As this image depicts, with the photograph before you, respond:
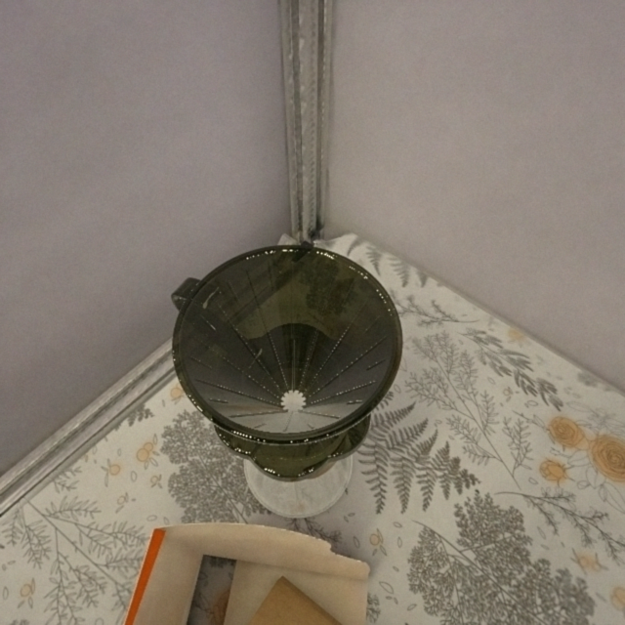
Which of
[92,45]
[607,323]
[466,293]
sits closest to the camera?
[92,45]

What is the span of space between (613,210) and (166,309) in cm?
40.3

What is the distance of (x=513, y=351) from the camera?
1.459 feet

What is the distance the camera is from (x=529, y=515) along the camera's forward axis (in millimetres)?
365

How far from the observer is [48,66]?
0.264m

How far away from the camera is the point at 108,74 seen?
293mm

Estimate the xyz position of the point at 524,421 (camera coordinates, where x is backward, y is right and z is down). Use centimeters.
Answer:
(-40.8, 18.9, 9.7)

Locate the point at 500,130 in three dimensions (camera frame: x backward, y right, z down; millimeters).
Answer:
(-337, 139, -134)

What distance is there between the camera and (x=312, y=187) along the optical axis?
48.9cm

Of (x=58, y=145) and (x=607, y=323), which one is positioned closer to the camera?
(x=58, y=145)

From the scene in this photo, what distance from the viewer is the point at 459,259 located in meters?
0.450

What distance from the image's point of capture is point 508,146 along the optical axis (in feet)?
1.120

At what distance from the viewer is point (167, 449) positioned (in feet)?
1.288

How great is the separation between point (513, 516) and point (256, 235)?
373 mm

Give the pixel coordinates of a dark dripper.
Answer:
[335,342]

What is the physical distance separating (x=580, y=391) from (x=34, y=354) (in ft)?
1.579

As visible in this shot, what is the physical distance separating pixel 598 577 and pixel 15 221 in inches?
19.10

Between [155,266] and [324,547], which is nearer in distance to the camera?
[324,547]
